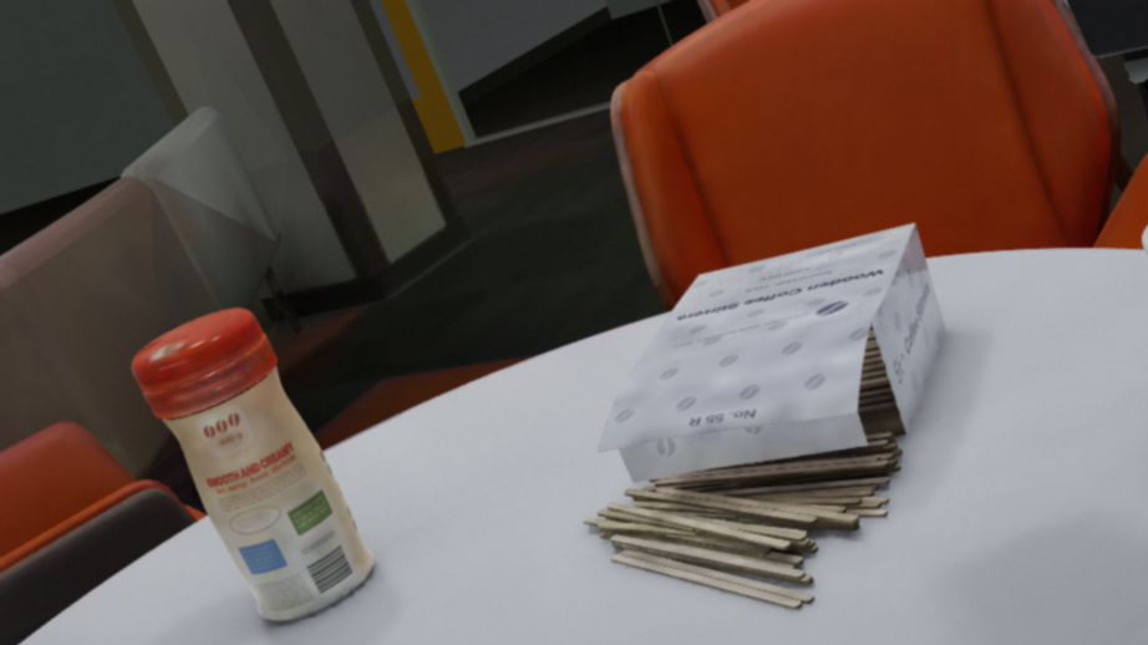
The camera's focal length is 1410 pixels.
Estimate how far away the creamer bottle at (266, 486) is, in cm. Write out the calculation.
Physical size ≈ 13.5 cm
Endpoints: (224, 401), (326, 606)
Size in pixels = sqrt((326 - 224)^2 + (606 - 401)^2) = 229 px
Depth = focal length * physical size / size in pixels = 1410 * 13.5 / 229 = 83.1 cm
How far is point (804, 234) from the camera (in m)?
1.664
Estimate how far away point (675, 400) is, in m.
0.749
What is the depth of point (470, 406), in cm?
106.0
